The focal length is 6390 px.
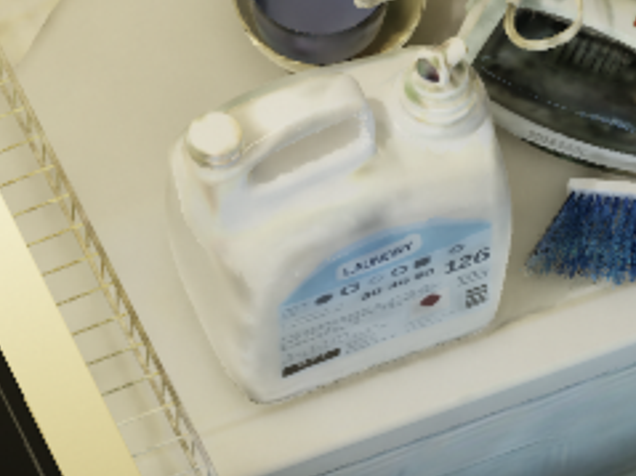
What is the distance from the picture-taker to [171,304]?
4.605 m

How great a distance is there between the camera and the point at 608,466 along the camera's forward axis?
4.740m

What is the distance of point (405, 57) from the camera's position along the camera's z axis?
450.0 centimetres

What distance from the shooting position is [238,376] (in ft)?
14.884

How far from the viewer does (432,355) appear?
4.581 m

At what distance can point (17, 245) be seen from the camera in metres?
3.743

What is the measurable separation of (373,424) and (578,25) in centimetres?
32.0

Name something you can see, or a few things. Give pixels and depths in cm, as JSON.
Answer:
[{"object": "large white detergent jug", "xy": [315, 253], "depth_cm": 442.9}, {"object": "iron", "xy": [554, 86], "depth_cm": 462.4}]

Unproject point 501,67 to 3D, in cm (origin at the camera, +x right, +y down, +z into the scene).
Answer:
(13.3, -12.3, 462.5)

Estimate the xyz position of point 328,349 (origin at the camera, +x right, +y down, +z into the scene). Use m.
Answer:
(0.008, 0.079, 4.528)

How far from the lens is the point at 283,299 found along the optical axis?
14.574 feet

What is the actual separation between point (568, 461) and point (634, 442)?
54 mm

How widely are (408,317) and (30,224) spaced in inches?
11.77

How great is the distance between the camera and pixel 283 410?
4558mm

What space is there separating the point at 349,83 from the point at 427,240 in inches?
5.28
